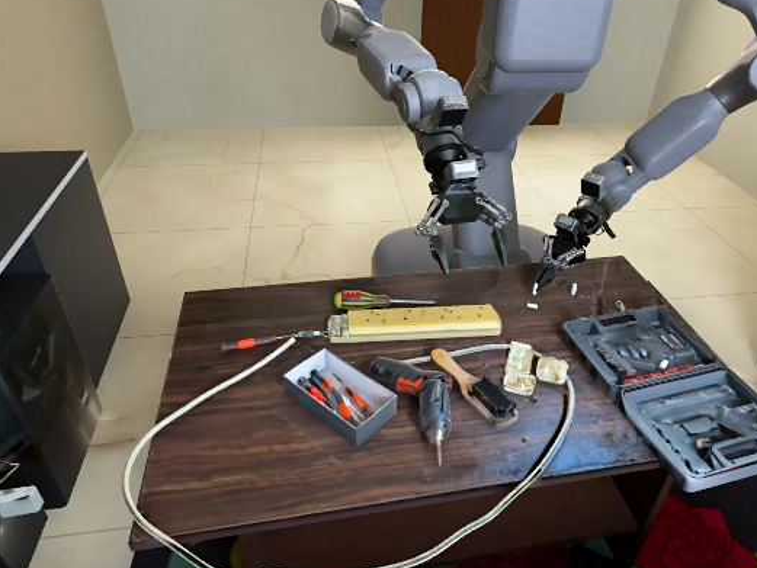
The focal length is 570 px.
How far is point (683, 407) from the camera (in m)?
0.882
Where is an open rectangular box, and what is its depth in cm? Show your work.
Location: (387, 404)
Edges: (319, 419), (357, 370)
Apparent size = √((357 − 319)² + (419 − 370)²) = 62 px
Actual size ≈ 9.4 cm
Depth = focal length × actual size / apparent size = 570 × 9.4 / 62 = 86.4 cm
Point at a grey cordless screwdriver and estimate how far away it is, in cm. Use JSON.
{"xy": [430, 392], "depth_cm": 83.8}
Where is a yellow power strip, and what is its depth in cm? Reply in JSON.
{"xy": [342, 323], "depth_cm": 101.0}
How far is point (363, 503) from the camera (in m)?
0.730
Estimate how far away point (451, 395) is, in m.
0.892
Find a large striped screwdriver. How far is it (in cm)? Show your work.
Location: (346, 298)
Edges: (334, 300), (434, 300)
Apparent size = 434 − 334 = 100 px
Actual size ≈ 18.9 cm
Depth = focal length × actual size / apparent size = 570 × 18.9 / 100 = 107.7 cm
